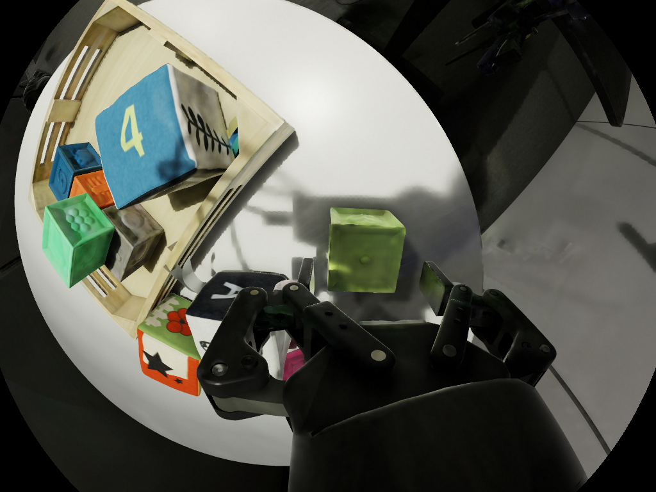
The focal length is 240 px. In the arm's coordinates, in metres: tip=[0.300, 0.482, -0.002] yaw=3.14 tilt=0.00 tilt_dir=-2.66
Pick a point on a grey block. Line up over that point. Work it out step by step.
Grey block: pixel (134, 223)
Going straight down, the gripper lands at: (365, 262)
Offset right in the picture ≈ -0.219 m
Offset up in the picture ≈ 0.021 m
Picture right, in the arm's axes = (cos(yaw), sin(yaw)) = (cos(3.14), sin(3.14)) = (-1.000, 0.002)
Picture up, in the arm's axes = (-sin(yaw), cos(yaw)) = (-0.002, -1.000)
Move = offset right · picture right + offset up · picture up = -0.219 · (-1.000, 0.002) + 0.021 · (-0.002, -1.000) = (0.219, -0.021) m
New position = tip + move = (0.300, 0.482) + (0.219, -0.021) = (0.519, 0.461) m
Distance to move = √(0.219² + (-0.021)²) = 0.220 m
Lined up already (within 0.02 m)? 0.220 ≥ 0.02, so no
